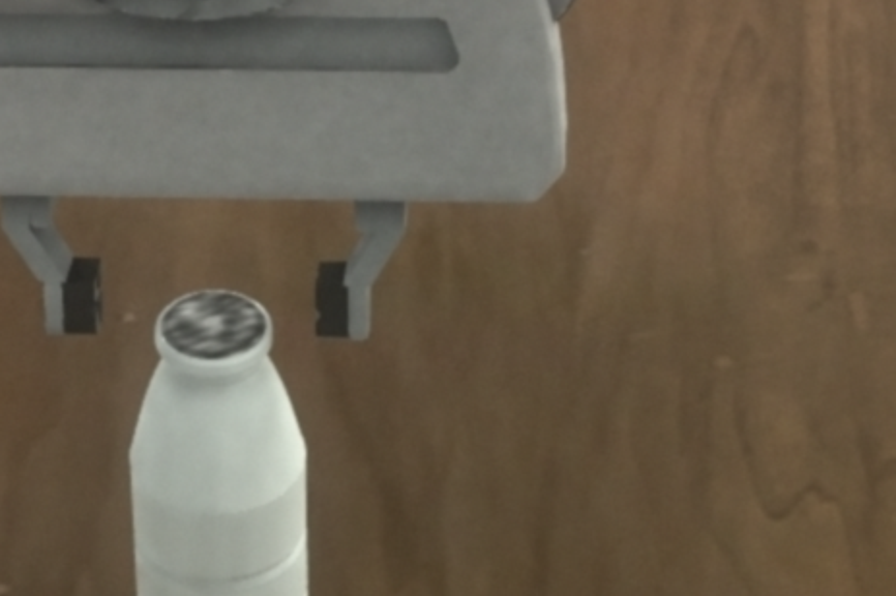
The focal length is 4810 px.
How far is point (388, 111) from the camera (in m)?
1.309
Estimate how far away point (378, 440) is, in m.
1.533
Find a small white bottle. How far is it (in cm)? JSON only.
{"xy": [198, 403], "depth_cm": 136.2}
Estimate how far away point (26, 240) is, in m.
1.344
